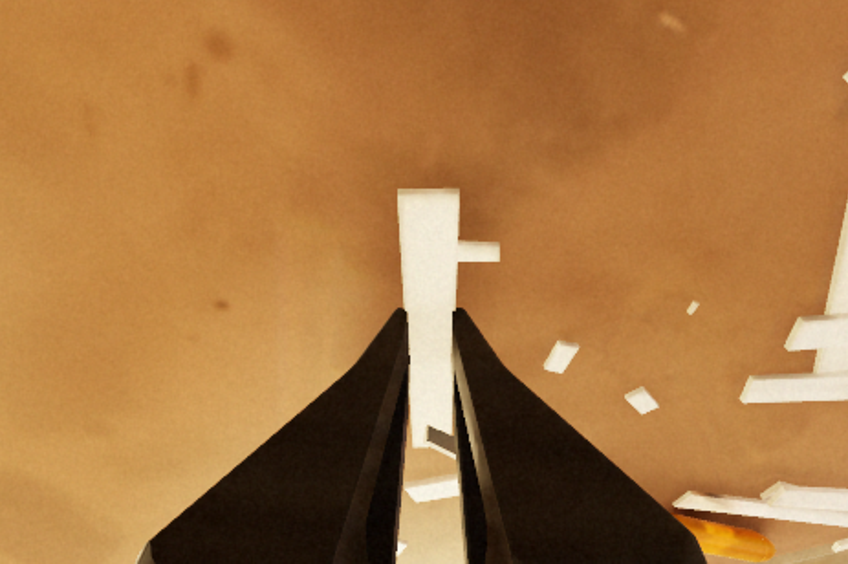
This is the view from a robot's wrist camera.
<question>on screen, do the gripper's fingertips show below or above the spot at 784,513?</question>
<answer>above</answer>
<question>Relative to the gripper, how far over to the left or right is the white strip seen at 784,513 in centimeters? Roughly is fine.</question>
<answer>15 cm right</answer>
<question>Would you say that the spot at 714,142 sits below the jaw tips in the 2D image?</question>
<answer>no</answer>
